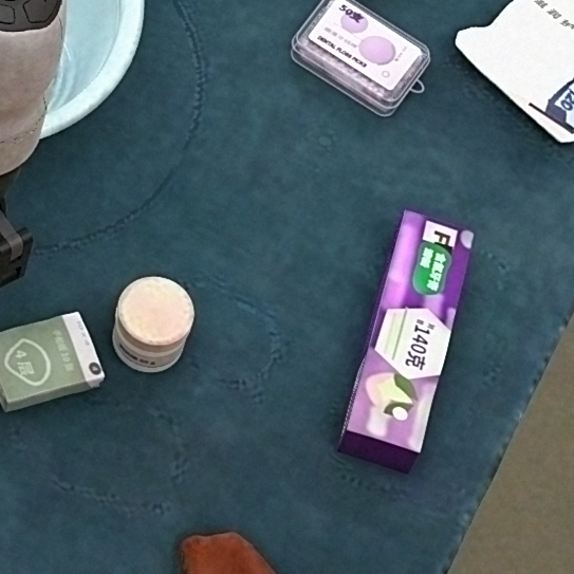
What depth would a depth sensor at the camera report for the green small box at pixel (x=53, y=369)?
2.60 m.
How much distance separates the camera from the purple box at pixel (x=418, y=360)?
2.63 m.
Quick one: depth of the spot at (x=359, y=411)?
2.60 m.
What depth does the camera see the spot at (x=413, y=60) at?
2.76 m.
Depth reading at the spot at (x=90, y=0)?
2.72 m.
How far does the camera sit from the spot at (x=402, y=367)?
2.63 m.
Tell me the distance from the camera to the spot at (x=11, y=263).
2.38 m.
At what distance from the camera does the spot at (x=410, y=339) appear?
2.64 m.
